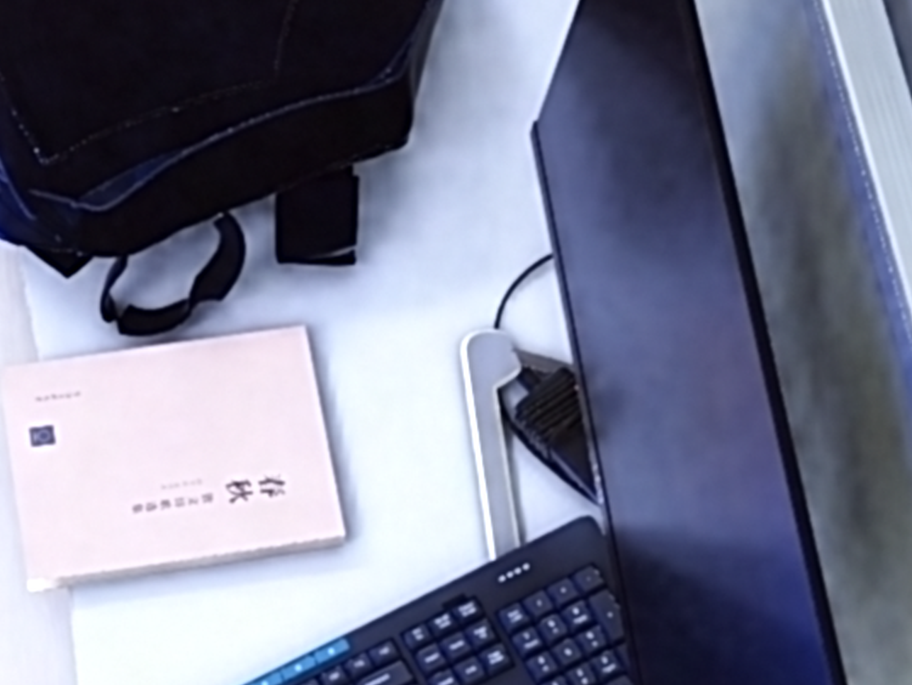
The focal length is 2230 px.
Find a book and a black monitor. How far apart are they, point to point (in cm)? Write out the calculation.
Book: pixel (106, 458), depth ≈ 154.0 cm
Black monitor: pixel (765, 680), depth ≈ 118.1 cm
Offset across the image ≈ 40.6 cm
Depth offset = 154.0 − 118.1 = 35.9 cm
Straight-line distance = √(offset across the image² + depth offset²) = √(40.6² + 35.9²) = 54.2 cm
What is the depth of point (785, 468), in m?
1.125
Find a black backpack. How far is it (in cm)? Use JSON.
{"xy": [119, 104], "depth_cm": 150.9}
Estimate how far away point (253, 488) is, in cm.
153.3
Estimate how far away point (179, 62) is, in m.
1.532
